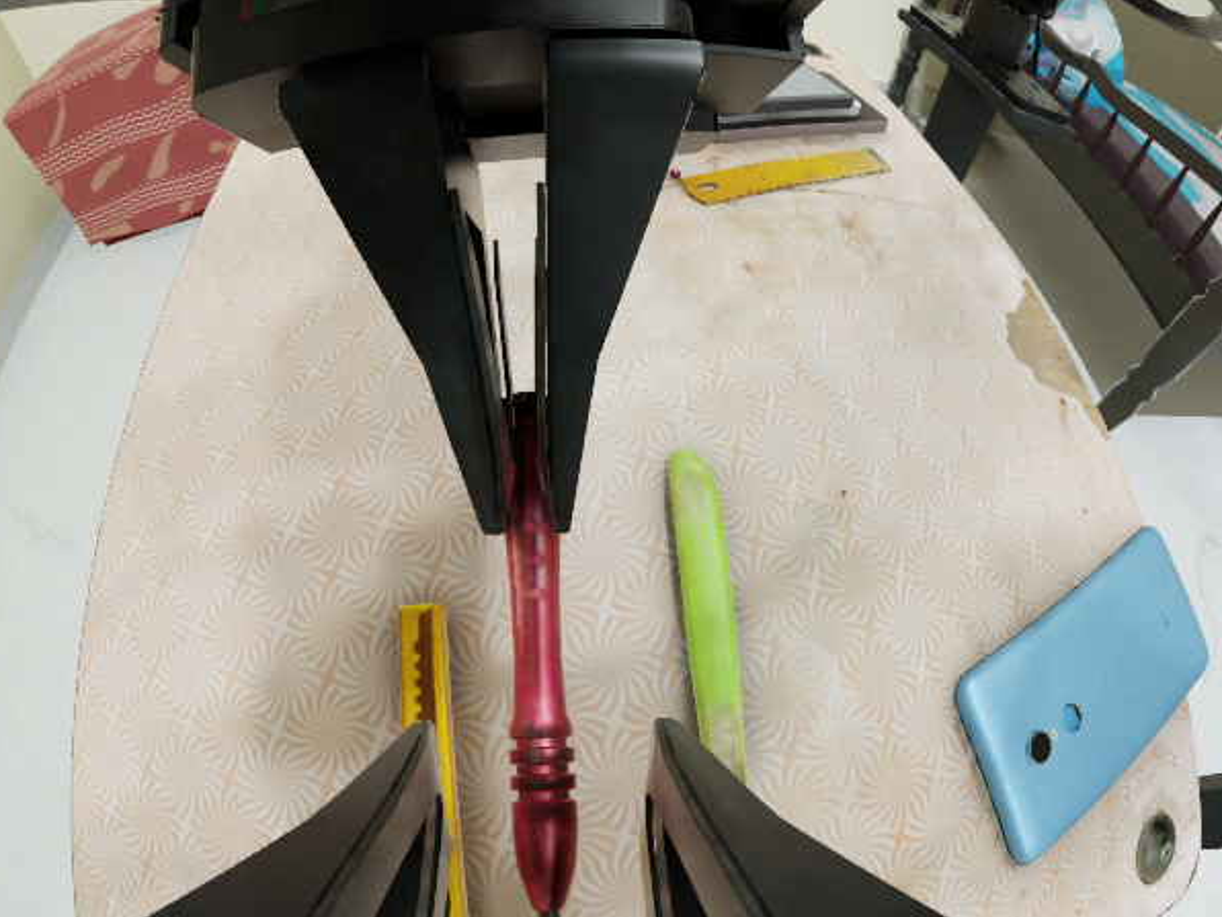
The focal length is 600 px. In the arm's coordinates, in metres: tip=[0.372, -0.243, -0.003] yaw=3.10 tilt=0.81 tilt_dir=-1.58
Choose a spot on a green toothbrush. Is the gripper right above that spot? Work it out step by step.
Green toothbrush: at (722, 702)
Spot straight below the gripper: (542, 756)
Error right in the image ≈ 0.048 m
Error up in the image ≈ 0.013 m
Image right, in the arm's axes = (cos(yaw), sin(yaw)) = (cos(3.10), sin(3.10)) = (-0.999, 0.042)
Image up, in the arm's axes = (-sin(yaw), cos(yaw)) = (-0.042, -0.999)
Move = error right * image right + error up * image up = 0.048 * (-0.999, 0.042) + 0.013 * (-0.042, -0.999) = (-0.048, -0.011) m
Target = tip + move = (0.372, -0.243) + (-0.048, -0.011) = (0.324, -0.254) m
Length of the move = sqrt((-0.048)^2 + (-0.011)^2) = 0.049 m
Lined up (within 0.02 m)? 0.049 >= 0.02, so no
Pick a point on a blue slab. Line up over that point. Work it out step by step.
Blue slab: at (1116, 649)
Spot straight below the gripper: (542, 756)
Error right in the image ≈ 0.214 m
Error up in the image ≈ 0.008 m
Image right, in the arm's axes = (cos(yaw), sin(yaw)) = (cos(3.10), sin(3.10)) = (-0.999, 0.042)
Image up, in the arm's axes = (-sin(yaw), cos(yaw)) = (-0.042, -0.999)
Move = error right * image right + error up * image up = 0.214 * (-0.999, 0.042) + 0.008 * (-0.042, -0.999) = (-0.214, 0.001) m
Target = tip + move = (0.372, -0.243) + (-0.214, 0.001) = (0.158, -0.242) m
Length of the move = sqrt((-0.214)^2 + 0.001^2) = 0.214 m
Lined up before moving (within 0.02 m)? 0.214 >= 0.02, so no
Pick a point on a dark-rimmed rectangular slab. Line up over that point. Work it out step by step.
Dark-rimmed rectangular slab: at (757, 130)
Spot straight below the gripper: (542, 756)
Error right in the image ≈ 0.122 m
Error up in the image ≈ 0.298 m
Image right, in the arm's axes = (cos(yaw), sin(yaw)) = (cos(3.10), sin(3.10)) = (-0.999, 0.042)
Image up, in the arm's axes = (-sin(yaw), cos(yaw)) = (-0.042, -0.999)
Move = error right * image right + error up * image up = 0.122 * (-0.999, 0.042) + 0.298 * (-0.042, -0.999) = (-0.134, -0.293) m
Target = tip + move = (0.372, -0.243) + (-0.134, -0.293) = (0.238, -0.536) m
Length of the move = sqrt((-0.134)^2 + (-0.293)^2) = 0.322 m
Lined up before moving (within 0.02 m)? 0.322 >= 0.02, so no
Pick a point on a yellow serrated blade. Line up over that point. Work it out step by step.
Yellow serrated blade: at (870, 158)
Spot straight below the gripper: (542, 756)
Error right in the image ≈ 0.193 m
Error up in the image ≈ 0.292 m
Image right, in the arm's axes = (cos(yaw), sin(yaw)) = (cos(3.10), sin(3.10)) = (-0.999, 0.042)
Image up, in the arm's axes = (-sin(yaw), cos(yaw)) = (-0.042, -0.999)
Move = error right * image right + error up * image up = 0.193 * (-0.999, 0.042) + 0.292 * (-0.042, -0.999) = (-0.205, -0.284) m
Target = tip + move = (0.372, -0.243) + (-0.205, -0.284) = (0.167, -0.527) m
Length of the move = sqrt((-0.205)^2 + (-0.284)^2) = 0.350 m
Lined up before moving (within 0.02 m)? 0.350 >= 0.02, so no
